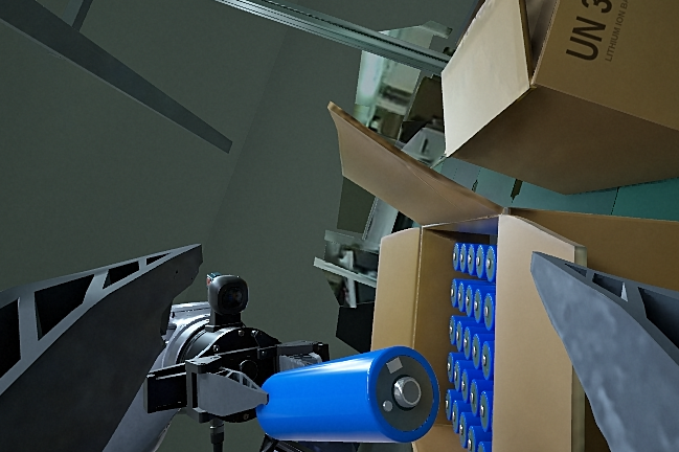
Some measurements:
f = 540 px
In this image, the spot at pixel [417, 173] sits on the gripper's right.
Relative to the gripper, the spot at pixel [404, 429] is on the right.
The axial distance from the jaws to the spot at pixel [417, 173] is 27.6 centimetres.
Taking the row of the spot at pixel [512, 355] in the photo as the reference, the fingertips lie above it.
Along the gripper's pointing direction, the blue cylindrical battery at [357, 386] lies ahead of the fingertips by 9.5 centimetres.
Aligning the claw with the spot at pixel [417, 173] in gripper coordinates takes 3.2 centimetres to the right and 7.1 centimetres down.
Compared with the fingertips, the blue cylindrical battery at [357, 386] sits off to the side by 0.6 centimetres to the left.
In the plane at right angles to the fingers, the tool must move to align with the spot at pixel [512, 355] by 7.9 centimetres to the right and 13.9 centimetres down.
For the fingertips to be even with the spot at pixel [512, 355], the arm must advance 15.6 centimetres.
